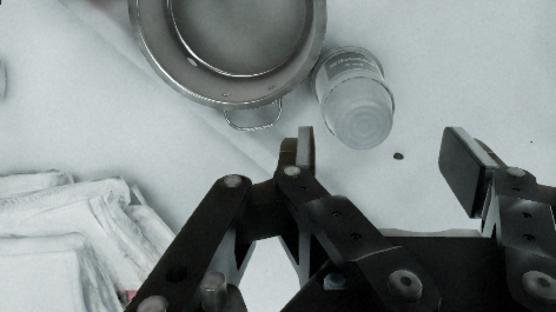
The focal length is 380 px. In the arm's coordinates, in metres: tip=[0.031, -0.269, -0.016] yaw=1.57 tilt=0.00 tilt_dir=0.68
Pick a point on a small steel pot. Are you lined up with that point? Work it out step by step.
Small steel pot: at (255, 31)
Going straight down, the gripper lands at: (371, 132)
Offset right in the image ~ -0.061 m
Offset up in the image ~ 0.035 m
Image right, in the arm's axes = (cos(yaw), sin(yaw)) = (cos(1.57), sin(1.57)) = (0.001, 1.000)
Image up, in the arm's axes = (-sin(yaw), cos(yaw)) = (-1.000, 0.001)
Move = offset right * image right + offset up * image up = -0.061 * (0.001, 1.000) + 0.035 * (-1.000, 0.001) = (-0.035, -0.061) m
Goal = tip + move = (0.031, -0.269) + (-0.035, -0.061) = (-0.004, -0.330) m
Distance to move = sqrt((-0.035)**2 + (-0.061)**2) = 0.070 m
Lined up (within 0.02 m)? 0.070 >= 0.02, so no
